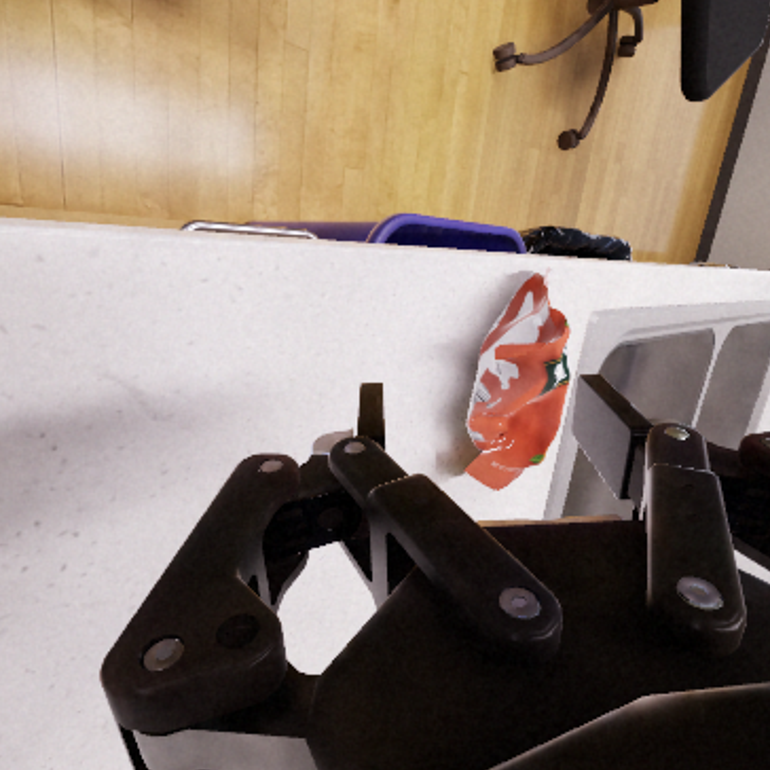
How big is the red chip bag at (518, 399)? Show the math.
Real span ≈ 14.5 cm
Endpoints: (501, 490), (542, 275)
Span in the image = √((542 − 501)² + (490 − 275)²) = 219 px
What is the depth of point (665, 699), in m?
0.042
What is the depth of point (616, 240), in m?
1.188
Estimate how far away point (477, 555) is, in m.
0.082
